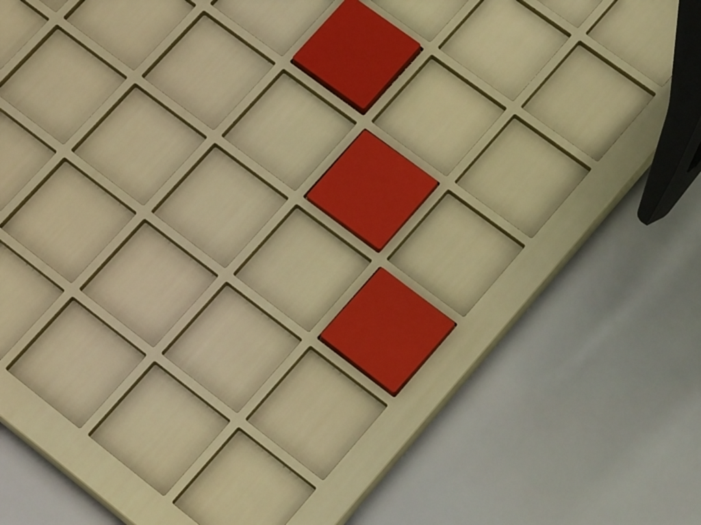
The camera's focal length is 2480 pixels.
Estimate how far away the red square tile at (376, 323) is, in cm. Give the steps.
Physical span ~ 2.6 cm
Endpoints: (349, 302), (425, 361)
Apparent span = sqrt((425 - 349)**2 + (361 - 302)**2) = 96 px
Depth = focal length * physical span / apparent span = 2480 * 2.6 / 96 = 67.2 cm
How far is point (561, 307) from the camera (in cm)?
67.1
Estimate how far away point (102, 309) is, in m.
0.665
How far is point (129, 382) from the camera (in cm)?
65.7
